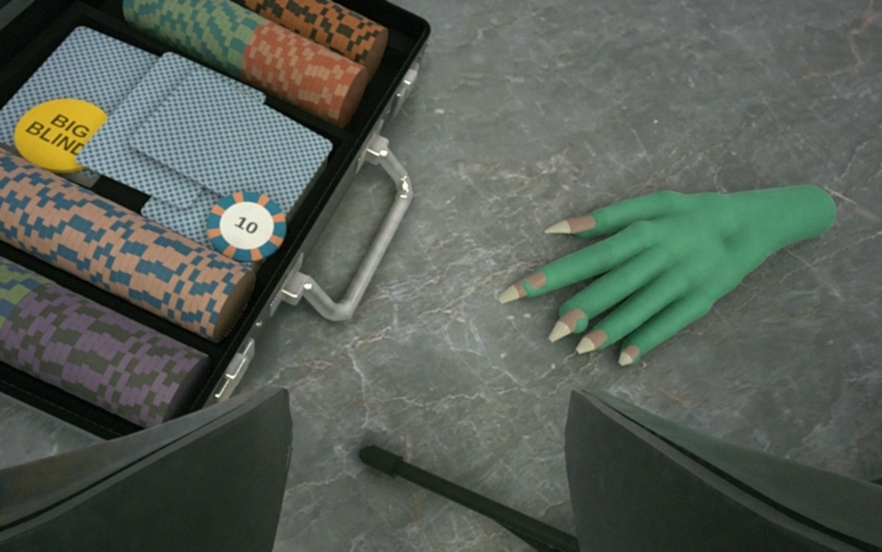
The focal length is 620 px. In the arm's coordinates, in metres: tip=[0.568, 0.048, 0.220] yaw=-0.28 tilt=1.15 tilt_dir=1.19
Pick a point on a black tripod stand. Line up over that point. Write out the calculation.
Black tripod stand: pixel (538, 530)
Spot straight below the gripper: (330, 515)
Gap right in the picture ≈ 0.085 m
Gap up in the picture ≈ -0.008 m
Picture right, in the arm's axes = (cos(yaw), sin(yaw)) = (cos(-0.28), sin(-0.28)) = (0.961, -0.276)
Picture up, in the arm's axes = (-sin(yaw), cos(yaw)) = (0.276, 0.961)
Move = gap right * picture right + gap up * picture up = 0.085 * (0.961, -0.276) + (-0.008) * (0.276, 0.961) = (0.079, -0.031) m
New position = tip + move = (0.568, 0.048) + (0.079, -0.031) = (0.647, 0.017) m
Length of the move = sqrt(0.079^2 + (-0.031)^2) = 0.085 m
Lined up already (within 0.02 m)? 0.085 >= 0.02, so no
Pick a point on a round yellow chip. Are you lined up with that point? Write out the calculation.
Round yellow chip: pixel (58, 122)
Spot straight below the gripper: (330, 515)
Gap right in the picture ≈ -0.158 m
Gap up in the picture ≈ 0.189 m
Picture right, in the arm's axes = (cos(yaw), sin(yaw)) = (cos(-0.28), sin(-0.28)) = (0.961, -0.276)
Picture up, in the arm's axes = (-sin(yaw), cos(yaw)) = (0.276, 0.961)
Move = gap right * picture right + gap up * picture up = -0.158 * (0.961, -0.276) + 0.189 * (0.276, 0.961) = (-0.100, 0.225) m
New position = tip + move = (0.568, 0.048) + (-0.100, 0.225) = (0.468, 0.273) m
Length of the move = sqrt((-0.100)^2 + 0.225^2) = 0.246 m
Lined up (within 0.02 m)? 0.246 >= 0.02, so no
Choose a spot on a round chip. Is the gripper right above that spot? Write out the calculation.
Round chip: pixel (235, 219)
Spot straight below the gripper: (330, 515)
Gap right in the picture ≈ -0.062 m
Gap up in the picture ≈ 0.138 m
Picture right, in the arm's axes = (cos(yaw), sin(yaw)) = (cos(-0.28), sin(-0.28)) = (0.961, -0.276)
Picture up, in the arm's axes = (-sin(yaw), cos(yaw)) = (0.276, 0.961)
Move = gap right * picture right + gap up * picture up = -0.062 * (0.961, -0.276) + 0.138 * (0.276, 0.961) = (-0.021, 0.150) m
New position = tip + move = (0.568, 0.048) + (-0.021, 0.150) = (0.547, 0.198) m
Length of the move = sqrt((-0.021)^2 + 0.150^2) = 0.151 m
Lined up (within 0.02 m)? 0.151 >= 0.02, so no
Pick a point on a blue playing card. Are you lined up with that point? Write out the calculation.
Blue playing card: pixel (251, 135)
Spot straight below the gripper: (330, 515)
Gap right in the picture ≈ -0.061 m
Gap up in the picture ≈ 0.194 m
Picture right, in the arm's axes = (cos(yaw), sin(yaw)) = (cos(-0.28), sin(-0.28)) = (0.961, -0.276)
Picture up, in the arm's axes = (-sin(yaw), cos(yaw)) = (0.276, 0.961)
Move = gap right * picture right + gap up * picture up = -0.061 * (0.961, -0.276) + 0.194 * (0.276, 0.961) = (-0.005, 0.203) m
New position = tip + move = (0.568, 0.048) + (-0.005, 0.203) = (0.563, 0.251) m
Length of the move = sqrt((-0.005)^2 + 0.203^2) = 0.203 m
Lined up (within 0.02 m)? 0.203 >= 0.02, so no
